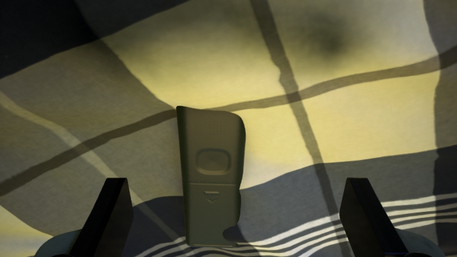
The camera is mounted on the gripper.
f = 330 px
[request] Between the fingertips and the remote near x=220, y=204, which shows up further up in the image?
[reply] The fingertips are further up in the image.
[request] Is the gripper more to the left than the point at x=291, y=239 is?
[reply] Yep
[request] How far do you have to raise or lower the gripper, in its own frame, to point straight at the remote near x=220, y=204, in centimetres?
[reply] Go 9.4 cm down.
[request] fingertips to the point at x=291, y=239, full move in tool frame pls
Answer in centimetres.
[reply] Go 5.2 cm right, 13.7 cm down and 8.5 cm forward.
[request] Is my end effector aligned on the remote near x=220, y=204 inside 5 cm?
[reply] Nope
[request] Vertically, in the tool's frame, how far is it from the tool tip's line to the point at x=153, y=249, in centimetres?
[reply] The point at x=153, y=249 is 17.2 cm down.
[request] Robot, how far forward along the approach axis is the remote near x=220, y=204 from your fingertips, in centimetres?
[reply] Around 8.3 cm forward.
